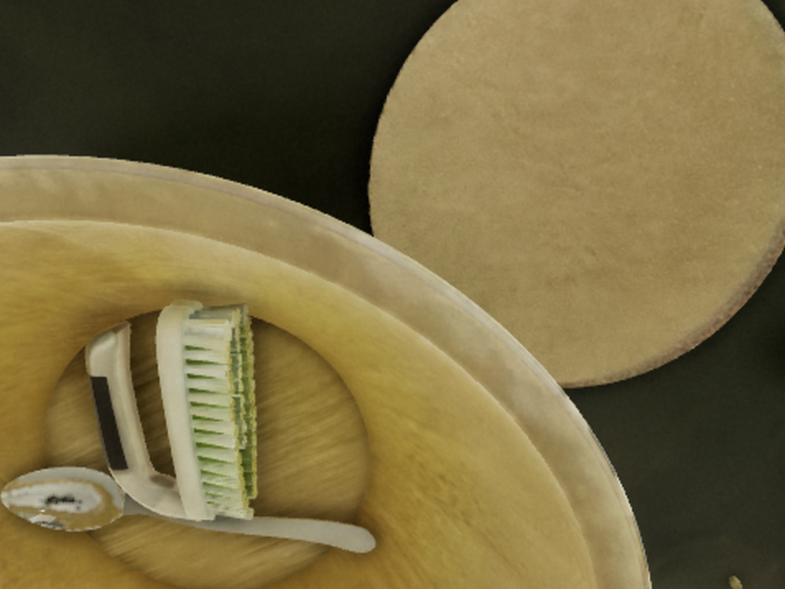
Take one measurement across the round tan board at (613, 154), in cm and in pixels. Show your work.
Actual span ~ 17.9 cm
Opposite edges: (441, 15), (765, 276)
Span in pixels = sqrt((765 - 441)**2 + (276 - 15)**2) = 416 px
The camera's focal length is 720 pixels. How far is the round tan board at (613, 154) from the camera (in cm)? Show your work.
Distance = focal length * actual span / span in pixels = 720 * 17.9 / 416 = 31.0 cm
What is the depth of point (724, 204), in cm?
30.1
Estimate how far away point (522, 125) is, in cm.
28.9
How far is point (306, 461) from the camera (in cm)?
34.0
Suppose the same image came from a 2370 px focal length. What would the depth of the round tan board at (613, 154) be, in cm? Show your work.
Distance = focal length * actual span / span in pixels = 2370 * 17.9 / 416 = 102.0 cm
